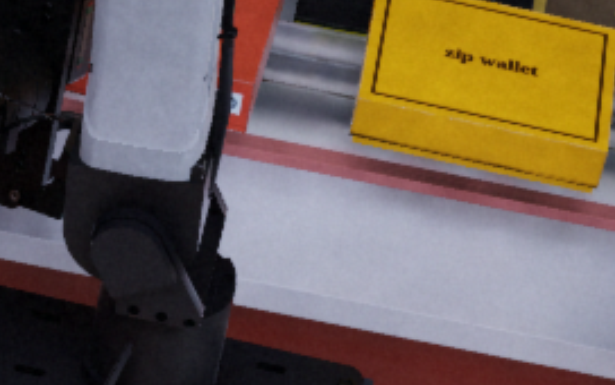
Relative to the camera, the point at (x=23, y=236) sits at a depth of 1.9 metres.
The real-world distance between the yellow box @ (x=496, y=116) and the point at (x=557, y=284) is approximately 0.1 metres.
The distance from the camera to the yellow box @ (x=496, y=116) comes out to 1.9 metres.
